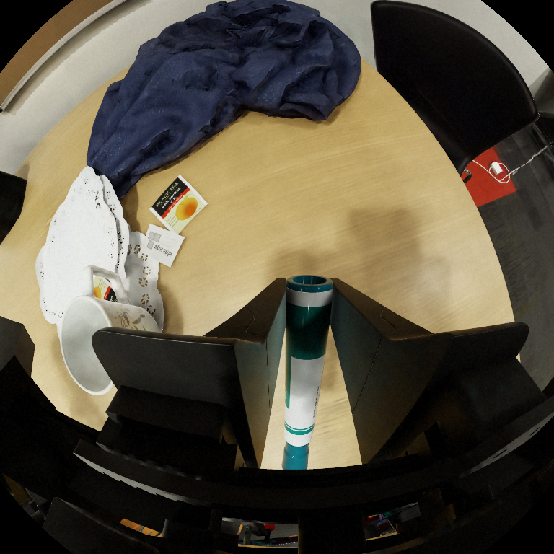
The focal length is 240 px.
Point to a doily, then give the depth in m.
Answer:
[84,244], 0.268 m

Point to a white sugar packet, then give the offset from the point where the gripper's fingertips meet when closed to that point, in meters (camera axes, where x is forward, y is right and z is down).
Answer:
(161,241), offset (0.148, -0.149, -0.048)

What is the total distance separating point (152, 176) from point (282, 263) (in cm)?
21.8

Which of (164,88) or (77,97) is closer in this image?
(164,88)

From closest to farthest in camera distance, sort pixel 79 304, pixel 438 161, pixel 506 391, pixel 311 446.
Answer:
pixel 506 391 < pixel 79 304 < pixel 311 446 < pixel 438 161

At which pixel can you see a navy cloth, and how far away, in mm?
(173,107), 240 mm

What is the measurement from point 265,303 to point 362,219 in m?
0.20

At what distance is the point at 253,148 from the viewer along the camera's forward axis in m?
0.26

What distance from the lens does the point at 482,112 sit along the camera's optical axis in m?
0.33

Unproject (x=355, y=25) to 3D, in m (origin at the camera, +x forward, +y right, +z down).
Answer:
(0.412, 0.247, -0.795)

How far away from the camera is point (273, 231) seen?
0.806 ft

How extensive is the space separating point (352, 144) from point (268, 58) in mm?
150

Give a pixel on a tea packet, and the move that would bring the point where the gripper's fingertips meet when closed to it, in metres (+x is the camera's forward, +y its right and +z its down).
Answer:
(176, 215), offset (0.152, -0.132, -0.079)

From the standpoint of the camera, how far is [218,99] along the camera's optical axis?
0.798 feet

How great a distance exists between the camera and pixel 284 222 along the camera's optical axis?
9.67 inches

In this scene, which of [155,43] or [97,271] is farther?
[155,43]

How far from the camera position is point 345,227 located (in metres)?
0.24

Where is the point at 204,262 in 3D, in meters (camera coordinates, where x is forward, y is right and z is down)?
(0.250, -0.079, -0.015)

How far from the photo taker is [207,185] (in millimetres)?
261

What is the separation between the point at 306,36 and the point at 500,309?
1.472ft

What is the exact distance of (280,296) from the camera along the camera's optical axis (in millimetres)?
80

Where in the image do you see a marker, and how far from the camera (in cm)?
[304, 376], 9.5 cm
